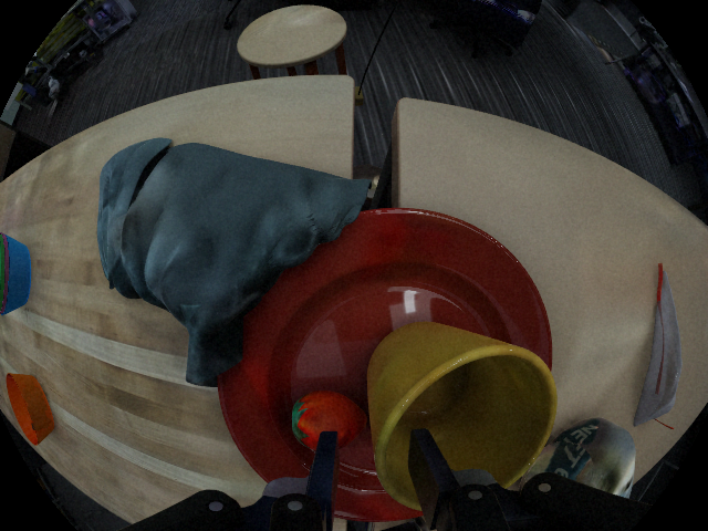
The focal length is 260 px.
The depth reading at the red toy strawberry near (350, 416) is 146 millimeters.
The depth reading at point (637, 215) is 204 millimeters.
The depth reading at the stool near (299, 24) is 552 millimeters.
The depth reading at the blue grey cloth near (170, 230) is 147 millimeters.
